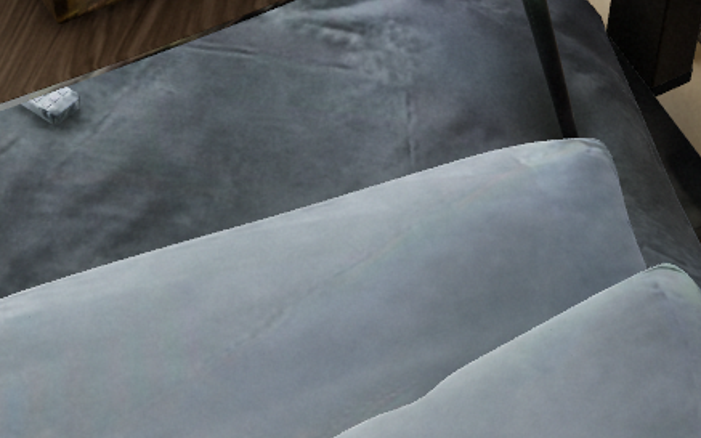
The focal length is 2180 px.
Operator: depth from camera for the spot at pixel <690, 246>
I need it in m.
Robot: 2.40 m
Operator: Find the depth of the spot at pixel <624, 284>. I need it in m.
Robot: 1.97 m
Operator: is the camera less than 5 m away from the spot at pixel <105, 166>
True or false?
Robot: True
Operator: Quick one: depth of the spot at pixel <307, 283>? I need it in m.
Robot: 2.06 m
